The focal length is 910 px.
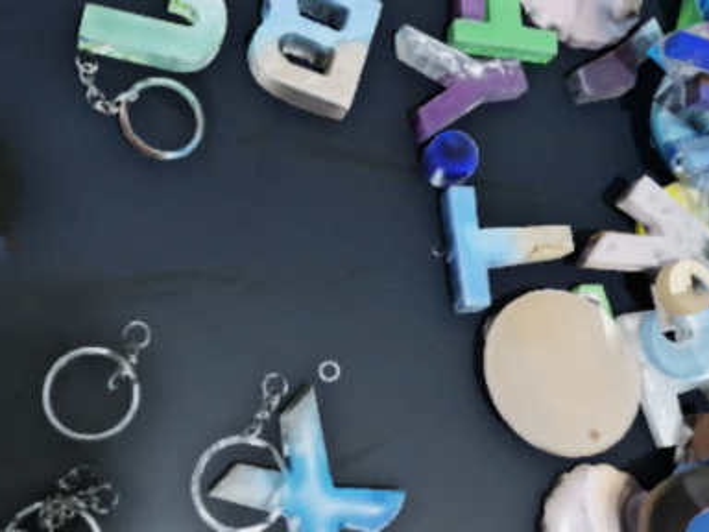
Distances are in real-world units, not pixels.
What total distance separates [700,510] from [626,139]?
0.460 ft

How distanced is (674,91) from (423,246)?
10.9 cm

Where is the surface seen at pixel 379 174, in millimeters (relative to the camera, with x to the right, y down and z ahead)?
(9, -32, 318)

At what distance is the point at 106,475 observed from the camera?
26.5 centimetres

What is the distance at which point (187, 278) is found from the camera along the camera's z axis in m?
0.288

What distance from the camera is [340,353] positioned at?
0.296 meters

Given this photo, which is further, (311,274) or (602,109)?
(602,109)

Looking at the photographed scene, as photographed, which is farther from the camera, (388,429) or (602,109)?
(602,109)

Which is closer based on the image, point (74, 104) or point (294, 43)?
point (74, 104)

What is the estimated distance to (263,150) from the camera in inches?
12.07

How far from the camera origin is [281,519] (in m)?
0.277

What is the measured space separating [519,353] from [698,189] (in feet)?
0.334

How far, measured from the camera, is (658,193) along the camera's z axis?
1.093 ft

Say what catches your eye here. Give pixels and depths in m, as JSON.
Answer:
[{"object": "beige oval disc", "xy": [569, 396], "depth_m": 0.307}, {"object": "green letter keyring", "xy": [194, 39], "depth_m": 0.298}]

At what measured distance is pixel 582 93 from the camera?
344 millimetres

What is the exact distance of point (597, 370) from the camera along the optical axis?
1.025 feet

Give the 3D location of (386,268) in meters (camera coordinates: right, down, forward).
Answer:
(0.011, 0.001, 0.309)

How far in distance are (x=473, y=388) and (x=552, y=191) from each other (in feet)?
0.270
